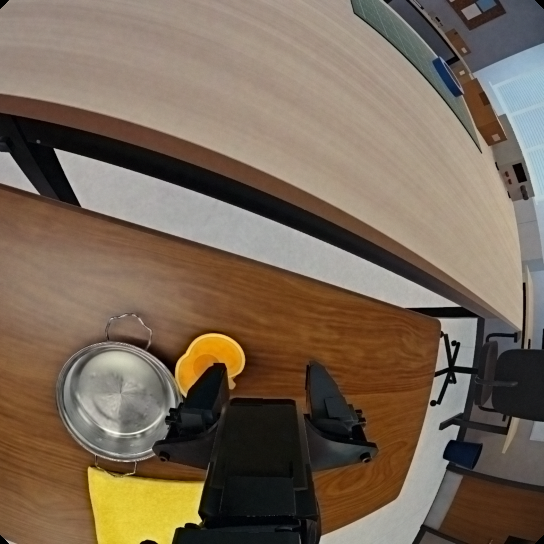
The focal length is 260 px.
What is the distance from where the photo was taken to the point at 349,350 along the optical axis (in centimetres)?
29.6

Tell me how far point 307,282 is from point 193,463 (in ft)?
0.69

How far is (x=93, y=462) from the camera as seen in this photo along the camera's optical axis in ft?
0.48

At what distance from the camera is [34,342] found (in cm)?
14.1

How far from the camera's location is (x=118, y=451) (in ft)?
0.47

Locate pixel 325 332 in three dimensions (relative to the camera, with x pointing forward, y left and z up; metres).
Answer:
(0.279, -0.059, -0.067)

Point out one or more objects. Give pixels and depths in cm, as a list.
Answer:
- silver metal pot [135,389]: 17.8 cm

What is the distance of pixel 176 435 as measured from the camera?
0.10 m

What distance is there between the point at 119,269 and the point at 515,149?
1.01 m

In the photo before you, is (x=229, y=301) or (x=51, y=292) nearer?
(x=51, y=292)

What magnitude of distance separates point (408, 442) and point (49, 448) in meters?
0.52

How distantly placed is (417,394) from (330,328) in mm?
259

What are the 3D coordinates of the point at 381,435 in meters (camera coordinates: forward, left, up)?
(0.319, -0.166, -0.249)

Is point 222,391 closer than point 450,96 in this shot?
Yes

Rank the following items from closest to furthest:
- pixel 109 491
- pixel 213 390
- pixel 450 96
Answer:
pixel 213 390
pixel 109 491
pixel 450 96

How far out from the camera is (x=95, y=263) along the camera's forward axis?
175 mm

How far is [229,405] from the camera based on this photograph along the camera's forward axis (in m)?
0.08

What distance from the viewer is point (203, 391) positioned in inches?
4.67
